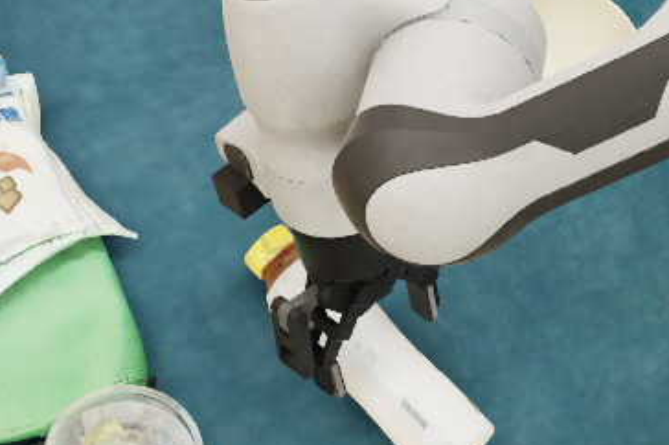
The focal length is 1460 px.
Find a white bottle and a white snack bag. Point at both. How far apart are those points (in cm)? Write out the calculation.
White bottle: at (453, 422), depth ≈ 104.0 cm
White snack bag: at (8, 227), depth ≈ 102.7 cm
Offset across the image ≈ 34.1 cm
Depth offset = 104.0 - 102.7 = 1.3 cm
Distance = √(offset across the image² + depth offset²) = √(34.1² + 1.3²) = 34.1 cm
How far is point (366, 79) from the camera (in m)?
0.827
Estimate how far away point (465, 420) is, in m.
1.044
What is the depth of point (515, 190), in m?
0.745
